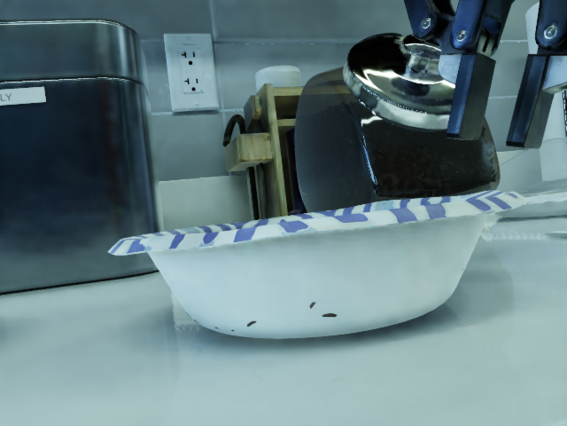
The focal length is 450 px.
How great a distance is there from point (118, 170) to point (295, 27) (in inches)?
18.19

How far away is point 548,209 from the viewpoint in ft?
1.663

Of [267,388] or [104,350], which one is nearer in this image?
[267,388]

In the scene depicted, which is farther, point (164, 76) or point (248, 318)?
point (164, 76)

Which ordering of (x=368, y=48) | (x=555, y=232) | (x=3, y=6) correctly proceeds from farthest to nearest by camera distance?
(x=3, y=6)
(x=368, y=48)
(x=555, y=232)

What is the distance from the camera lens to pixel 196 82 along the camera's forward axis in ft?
2.161

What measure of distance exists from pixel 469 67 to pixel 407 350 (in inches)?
5.40

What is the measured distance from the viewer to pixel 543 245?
285mm

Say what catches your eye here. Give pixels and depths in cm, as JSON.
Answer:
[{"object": "bowl", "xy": [425, 258], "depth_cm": 12.6}]

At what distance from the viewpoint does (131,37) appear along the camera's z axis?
1.272 feet

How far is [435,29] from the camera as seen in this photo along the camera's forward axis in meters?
0.205

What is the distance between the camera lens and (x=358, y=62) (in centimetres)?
40.9

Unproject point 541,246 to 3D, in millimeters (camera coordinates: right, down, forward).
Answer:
(163, 21, 282)

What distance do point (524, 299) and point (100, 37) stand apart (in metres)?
0.361

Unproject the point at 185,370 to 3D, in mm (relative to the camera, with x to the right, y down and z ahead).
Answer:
(-27, 43, 121)

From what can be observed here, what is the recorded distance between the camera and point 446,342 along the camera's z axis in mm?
120

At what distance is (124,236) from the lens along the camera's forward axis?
36.9cm

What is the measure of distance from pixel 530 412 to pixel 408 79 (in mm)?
361
